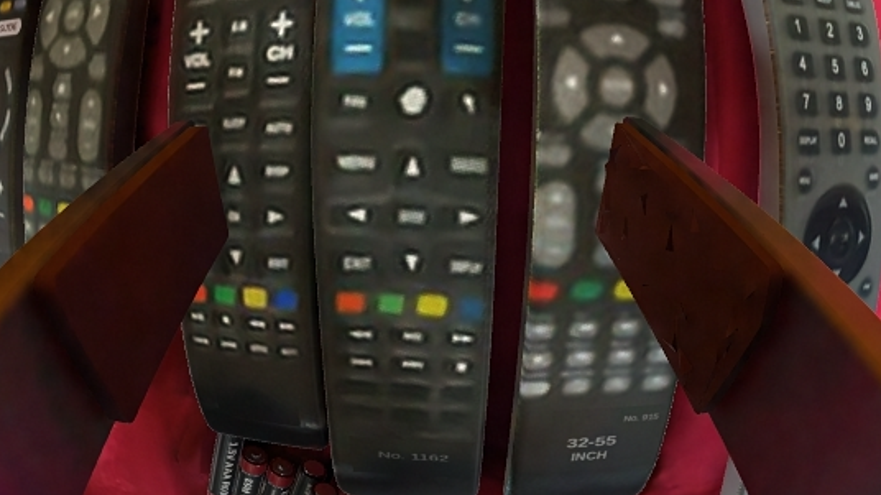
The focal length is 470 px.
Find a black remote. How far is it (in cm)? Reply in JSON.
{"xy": [416, 120], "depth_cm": 10.4}
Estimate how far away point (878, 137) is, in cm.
9.6
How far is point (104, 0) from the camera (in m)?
0.102
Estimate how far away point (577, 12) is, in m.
0.101
